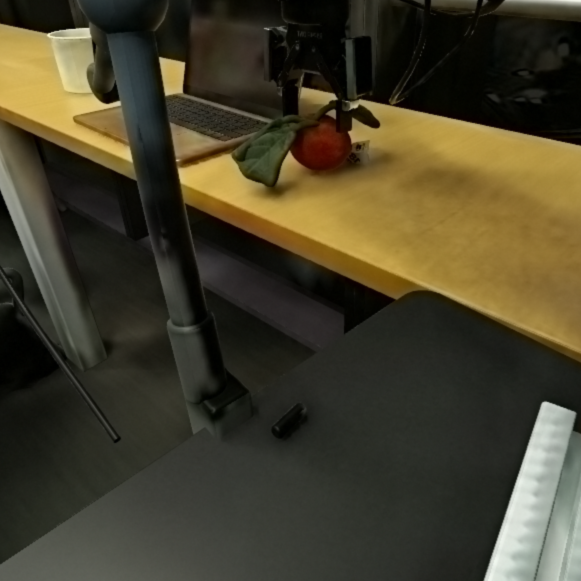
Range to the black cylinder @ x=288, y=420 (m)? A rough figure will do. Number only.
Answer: 0.30
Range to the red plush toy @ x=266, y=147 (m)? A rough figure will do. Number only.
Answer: 0.59
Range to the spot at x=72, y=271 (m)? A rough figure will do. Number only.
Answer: 1.33
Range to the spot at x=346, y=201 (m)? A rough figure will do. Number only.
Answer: 0.58
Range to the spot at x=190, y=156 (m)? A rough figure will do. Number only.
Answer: 0.69
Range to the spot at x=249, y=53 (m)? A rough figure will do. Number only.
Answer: 0.84
